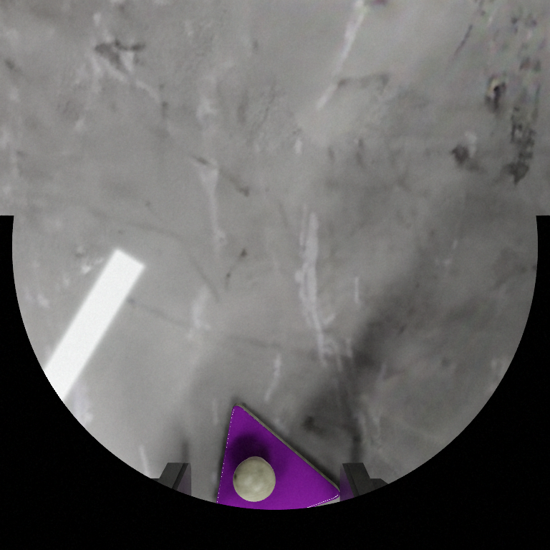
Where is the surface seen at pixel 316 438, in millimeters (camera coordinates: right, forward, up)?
(14, 173, -55)

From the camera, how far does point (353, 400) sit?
173 mm

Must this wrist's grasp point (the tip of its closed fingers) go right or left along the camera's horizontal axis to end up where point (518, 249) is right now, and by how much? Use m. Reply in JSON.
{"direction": "right", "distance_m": 0.083}

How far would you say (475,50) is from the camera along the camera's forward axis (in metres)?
0.168

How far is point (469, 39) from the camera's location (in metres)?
0.168

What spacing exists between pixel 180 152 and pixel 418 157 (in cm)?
7.8

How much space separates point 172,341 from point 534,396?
162 mm

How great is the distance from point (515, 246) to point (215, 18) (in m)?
0.123

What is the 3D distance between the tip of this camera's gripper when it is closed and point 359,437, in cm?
3.7

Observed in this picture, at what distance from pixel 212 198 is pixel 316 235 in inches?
1.43

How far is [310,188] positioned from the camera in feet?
0.558

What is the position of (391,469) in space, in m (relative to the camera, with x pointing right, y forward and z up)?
(0.039, 0.174, -0.065)

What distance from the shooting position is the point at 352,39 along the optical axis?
0.168m

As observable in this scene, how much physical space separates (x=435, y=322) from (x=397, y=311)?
0.013 meters

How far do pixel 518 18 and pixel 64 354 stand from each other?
0.604 ft

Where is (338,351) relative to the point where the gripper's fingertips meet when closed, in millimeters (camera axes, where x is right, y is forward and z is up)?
(24, 11, 44)

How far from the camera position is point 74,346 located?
17.2 centimetres

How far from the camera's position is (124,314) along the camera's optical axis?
172mm

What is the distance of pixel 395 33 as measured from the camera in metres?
0.168

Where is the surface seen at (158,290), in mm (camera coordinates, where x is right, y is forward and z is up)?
(-38, 171, -5)

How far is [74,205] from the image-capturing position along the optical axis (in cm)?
17.0
